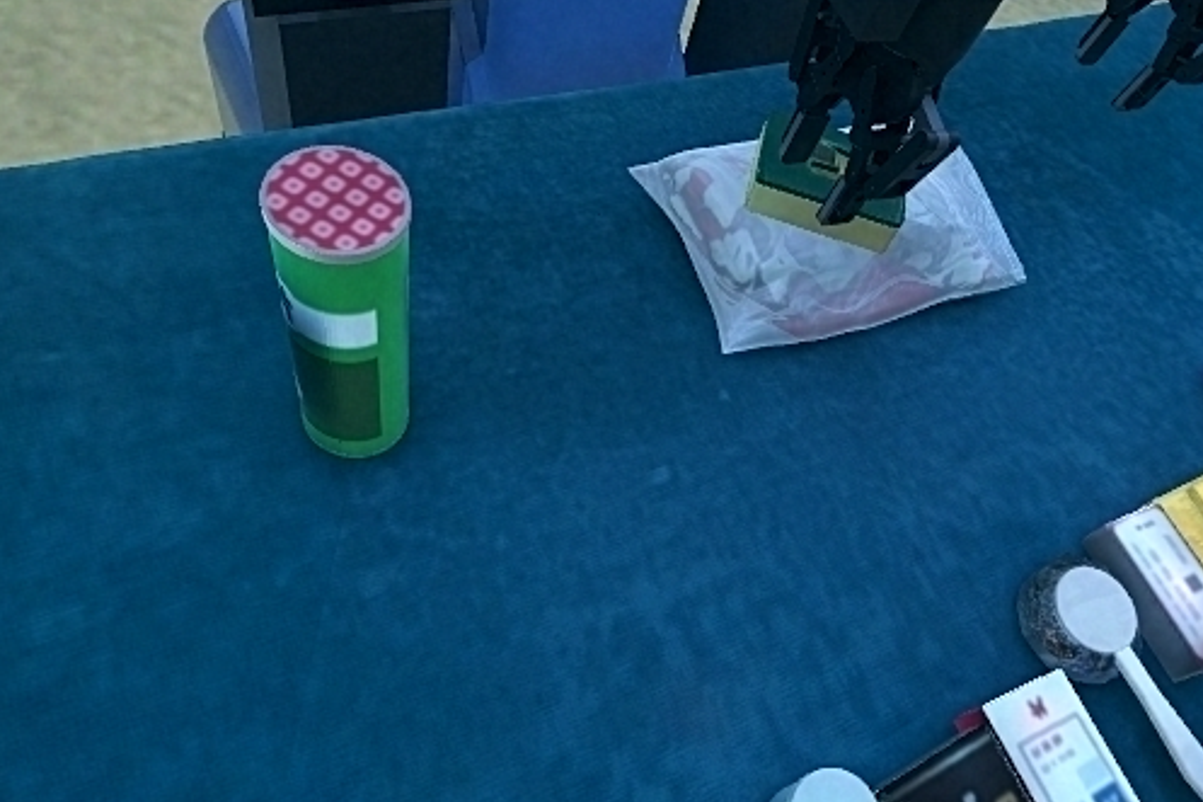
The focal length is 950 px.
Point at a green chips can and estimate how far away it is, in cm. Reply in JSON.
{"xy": [364, 350], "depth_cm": 49.9}
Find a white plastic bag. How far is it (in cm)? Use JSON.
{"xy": [778, 287], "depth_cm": 69.2}
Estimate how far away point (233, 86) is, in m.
1.176
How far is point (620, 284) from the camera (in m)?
0.712
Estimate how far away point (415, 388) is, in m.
0.629
